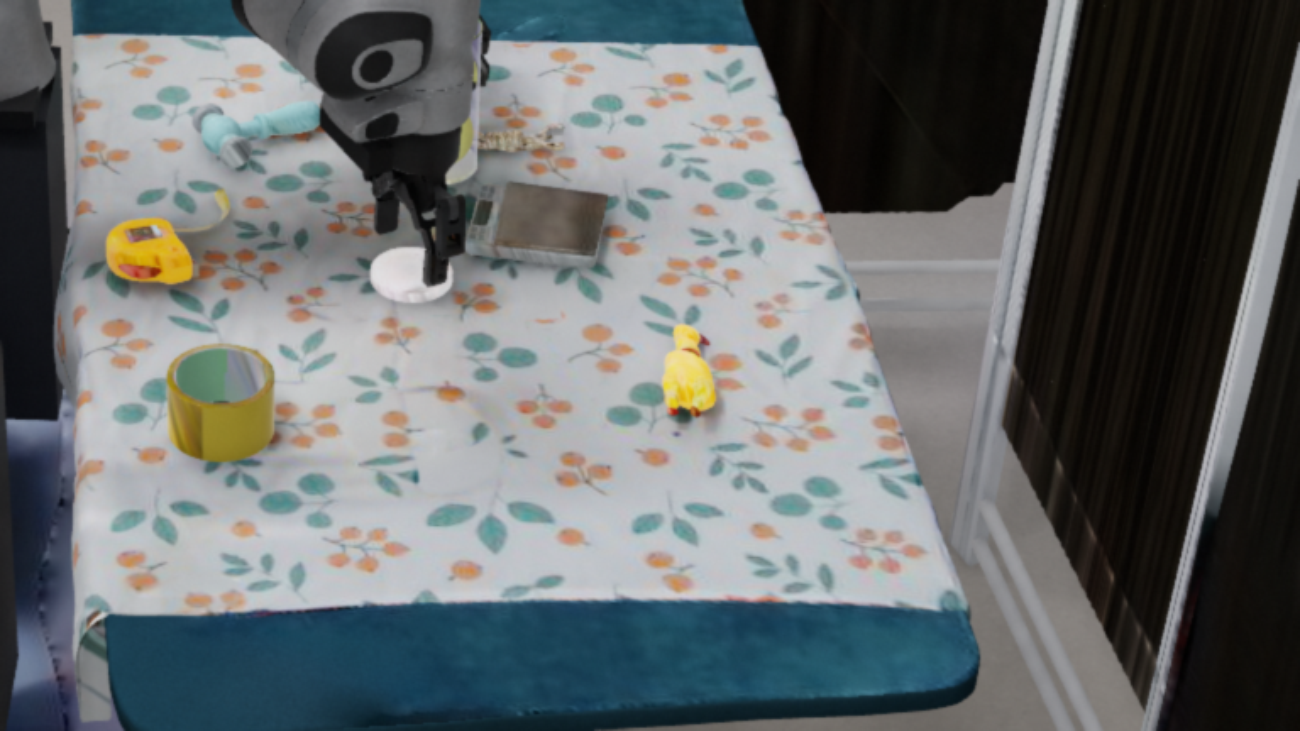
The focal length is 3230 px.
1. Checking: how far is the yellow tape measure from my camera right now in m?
2.97m
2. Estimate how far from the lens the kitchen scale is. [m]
3.04m
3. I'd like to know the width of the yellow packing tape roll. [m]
0.09m
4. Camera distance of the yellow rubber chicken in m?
2.87m
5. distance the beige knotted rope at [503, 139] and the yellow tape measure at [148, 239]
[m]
0.40m
